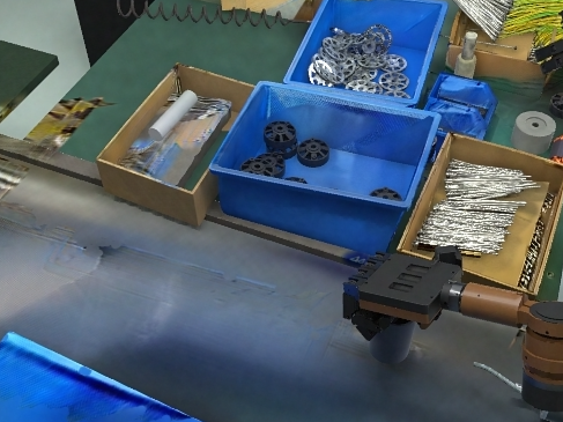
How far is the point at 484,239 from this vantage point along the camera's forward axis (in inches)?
59.44

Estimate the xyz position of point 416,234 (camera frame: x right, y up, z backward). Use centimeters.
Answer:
(27.5, -4.7, -156.7)

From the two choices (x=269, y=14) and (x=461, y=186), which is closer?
(x=461, y=186)

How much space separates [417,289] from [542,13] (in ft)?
3.626

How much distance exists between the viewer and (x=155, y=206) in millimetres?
1653

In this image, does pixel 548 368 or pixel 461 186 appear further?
pixel 461 186

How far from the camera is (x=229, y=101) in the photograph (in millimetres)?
1833

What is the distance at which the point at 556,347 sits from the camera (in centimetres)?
105.5

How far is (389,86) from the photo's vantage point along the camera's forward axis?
1.915 m

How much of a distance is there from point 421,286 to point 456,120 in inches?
28.44

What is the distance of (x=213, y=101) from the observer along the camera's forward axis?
183.5cm

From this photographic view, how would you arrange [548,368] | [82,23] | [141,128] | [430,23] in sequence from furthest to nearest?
[82,23] > [430,23] > [141,128] > [548,368]

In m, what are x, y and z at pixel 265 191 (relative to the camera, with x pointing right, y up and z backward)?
(-0.033, 0.040, -1.544)

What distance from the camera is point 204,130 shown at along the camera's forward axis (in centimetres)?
177.1

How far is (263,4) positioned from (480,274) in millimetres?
1093

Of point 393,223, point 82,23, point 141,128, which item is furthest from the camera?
point 82,23

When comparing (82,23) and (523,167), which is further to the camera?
(82,23)

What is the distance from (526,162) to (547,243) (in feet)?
0.790

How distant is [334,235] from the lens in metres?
1.559

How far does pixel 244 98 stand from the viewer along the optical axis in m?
1.828

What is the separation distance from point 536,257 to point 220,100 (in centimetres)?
80.6

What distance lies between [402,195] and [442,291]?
21.22 inches

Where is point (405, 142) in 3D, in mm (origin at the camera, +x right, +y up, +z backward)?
(271, 149, -1694)
